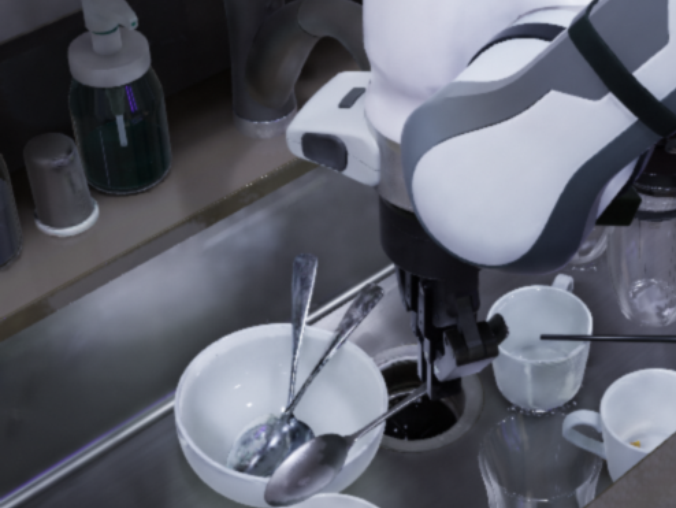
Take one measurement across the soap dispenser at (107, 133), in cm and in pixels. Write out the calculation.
Physical size ≈ 6.9 cm
Edges: (75, 138), (168, 125)
Size in pixels = √((168 - 75)² + (138 - 125)²) = 94 px
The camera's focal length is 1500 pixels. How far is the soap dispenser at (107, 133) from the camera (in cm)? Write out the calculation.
Distance = focal length · physical size / size in pixels = 1500 · 6.9 / 94 = 110.1 cm
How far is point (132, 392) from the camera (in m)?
1.203
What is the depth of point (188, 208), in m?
1.154
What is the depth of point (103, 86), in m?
1.102
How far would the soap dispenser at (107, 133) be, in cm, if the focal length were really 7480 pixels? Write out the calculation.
Distance = focal length · physical size / size in pixels = 7480 · 6.9 / 94 = 549.1 cm
